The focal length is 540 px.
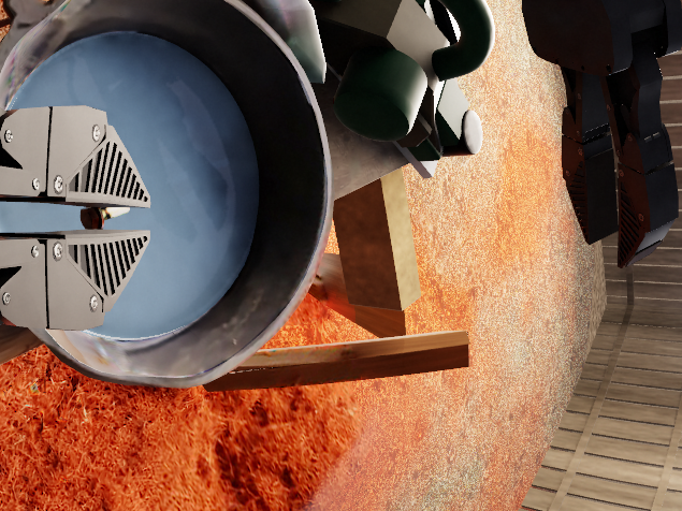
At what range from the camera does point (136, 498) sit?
805mm

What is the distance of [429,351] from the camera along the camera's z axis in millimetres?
916

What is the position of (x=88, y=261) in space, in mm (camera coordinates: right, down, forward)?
(-76, 3, 150)

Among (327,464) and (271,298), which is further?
(327,464)

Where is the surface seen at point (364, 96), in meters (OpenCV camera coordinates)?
(0.021, -0.135, 0.442)

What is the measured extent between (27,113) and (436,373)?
6.643ft

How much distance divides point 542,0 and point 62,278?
268 mm

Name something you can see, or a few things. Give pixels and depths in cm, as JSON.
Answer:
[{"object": "planer", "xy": [368, 28], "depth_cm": 44.5}]

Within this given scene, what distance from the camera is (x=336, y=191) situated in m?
0.53

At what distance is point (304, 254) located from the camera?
0.38 metres

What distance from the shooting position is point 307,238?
377mm

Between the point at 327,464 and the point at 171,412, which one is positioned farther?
the point at 327,464

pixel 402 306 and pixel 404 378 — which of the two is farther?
pixel 404 378

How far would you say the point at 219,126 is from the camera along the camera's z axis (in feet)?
1.20

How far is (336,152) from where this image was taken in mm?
522

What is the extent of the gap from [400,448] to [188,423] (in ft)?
3.17

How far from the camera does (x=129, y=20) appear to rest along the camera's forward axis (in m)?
0.28

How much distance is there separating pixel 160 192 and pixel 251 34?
0.385 feet
